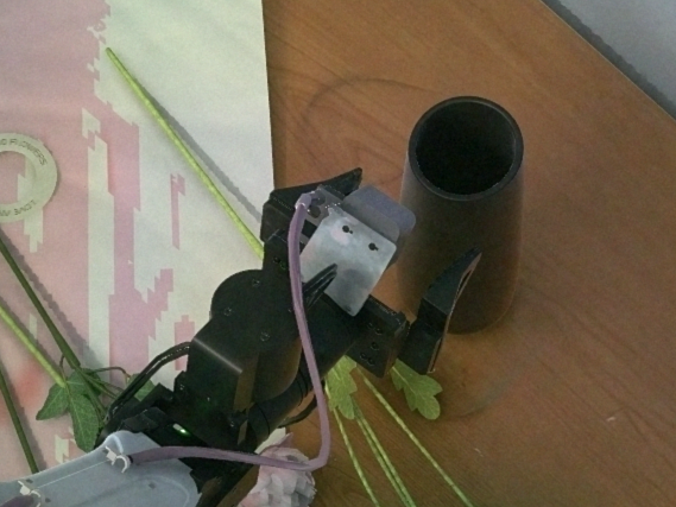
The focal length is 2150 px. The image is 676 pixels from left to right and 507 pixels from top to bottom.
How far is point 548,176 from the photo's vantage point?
163.1cm

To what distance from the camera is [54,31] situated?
1.677 meters

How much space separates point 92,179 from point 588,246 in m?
0.376

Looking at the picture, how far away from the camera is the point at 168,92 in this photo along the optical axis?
1649 millimetres

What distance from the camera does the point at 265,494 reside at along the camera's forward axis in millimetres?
1466

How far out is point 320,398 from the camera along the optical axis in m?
1.221

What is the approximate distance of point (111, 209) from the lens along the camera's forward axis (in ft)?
5.301

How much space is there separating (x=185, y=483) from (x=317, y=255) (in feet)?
0.584

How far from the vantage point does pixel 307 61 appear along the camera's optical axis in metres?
1.676

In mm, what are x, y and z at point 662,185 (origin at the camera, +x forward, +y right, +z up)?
(1627, 246, 51)

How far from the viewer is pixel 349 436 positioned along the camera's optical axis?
1542 mm

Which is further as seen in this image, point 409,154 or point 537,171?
point 537,171

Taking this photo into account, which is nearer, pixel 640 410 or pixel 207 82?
pixel 640 410

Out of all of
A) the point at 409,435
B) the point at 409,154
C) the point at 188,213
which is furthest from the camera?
the point at 188,213

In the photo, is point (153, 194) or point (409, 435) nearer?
point (409, 435)

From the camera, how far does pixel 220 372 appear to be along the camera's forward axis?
1230 mm

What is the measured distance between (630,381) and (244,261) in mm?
296

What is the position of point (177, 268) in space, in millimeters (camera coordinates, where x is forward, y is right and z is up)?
(1593, -119, -11)

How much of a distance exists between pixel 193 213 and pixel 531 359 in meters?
0.275

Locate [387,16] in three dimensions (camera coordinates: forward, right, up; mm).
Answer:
(1693, 39, 187)

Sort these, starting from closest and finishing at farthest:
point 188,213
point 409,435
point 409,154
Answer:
point 409,154 → point 409,435 → point 188,213

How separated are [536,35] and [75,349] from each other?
1.437 ft

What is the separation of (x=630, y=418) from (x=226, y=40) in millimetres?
425
